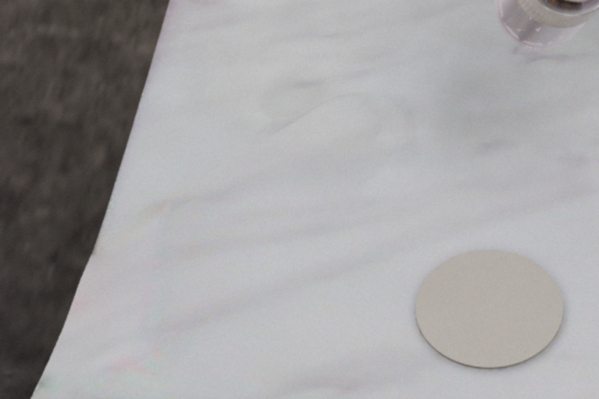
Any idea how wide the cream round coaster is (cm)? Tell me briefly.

The estimated width of the cream round coaster is 13 cm.

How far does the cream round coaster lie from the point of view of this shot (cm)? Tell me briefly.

The cream round coaster has a depth from the camera of 293 cm.

